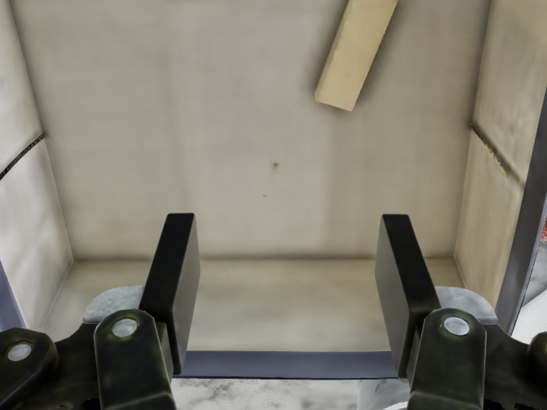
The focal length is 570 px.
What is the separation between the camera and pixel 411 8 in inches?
13.80

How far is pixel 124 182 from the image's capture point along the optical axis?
1.379ft

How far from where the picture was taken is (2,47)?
0.34 meters

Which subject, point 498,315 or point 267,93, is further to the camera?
point 267,93

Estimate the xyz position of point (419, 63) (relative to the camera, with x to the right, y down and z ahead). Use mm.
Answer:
(95, -92, 369)

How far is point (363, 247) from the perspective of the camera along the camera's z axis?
0.45m

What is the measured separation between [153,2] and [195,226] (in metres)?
0.25

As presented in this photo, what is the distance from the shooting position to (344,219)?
0.43 meters

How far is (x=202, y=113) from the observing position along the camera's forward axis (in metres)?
0.39

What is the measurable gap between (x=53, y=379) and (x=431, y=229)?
0.37 m

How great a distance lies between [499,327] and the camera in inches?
4.55

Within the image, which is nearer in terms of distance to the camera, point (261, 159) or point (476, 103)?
point (476, 103)

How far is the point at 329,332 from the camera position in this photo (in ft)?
1.29

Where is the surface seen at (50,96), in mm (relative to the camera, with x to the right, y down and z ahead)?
(-151, -73, 385)

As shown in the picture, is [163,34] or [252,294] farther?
[252,294]

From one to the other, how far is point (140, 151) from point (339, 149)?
142mm

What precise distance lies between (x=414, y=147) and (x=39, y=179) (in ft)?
0.86
